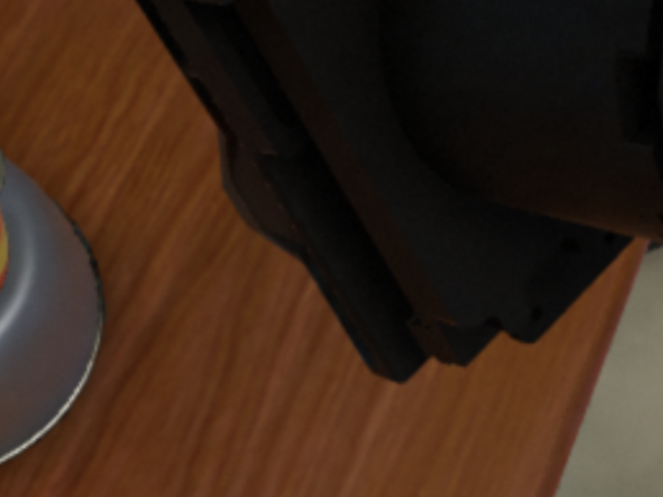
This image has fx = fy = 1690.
Q: Which sits in front relative to the camera, the spot at pixel (x=159, y=170) or the spot at pixel (x=572, y=188)?
A: The spot at pixel (x=572, y=188).
Q: depth of the spot at pixel (x=213, y=418)
[centimetres]
A: 56.6 centimeters.
Q: Work out whether the spot at pixel (x=206, y=152) or the spot at pixel (x=646, y=1) is the more distant one.
A: The spot at pixel (x=206, y=152).
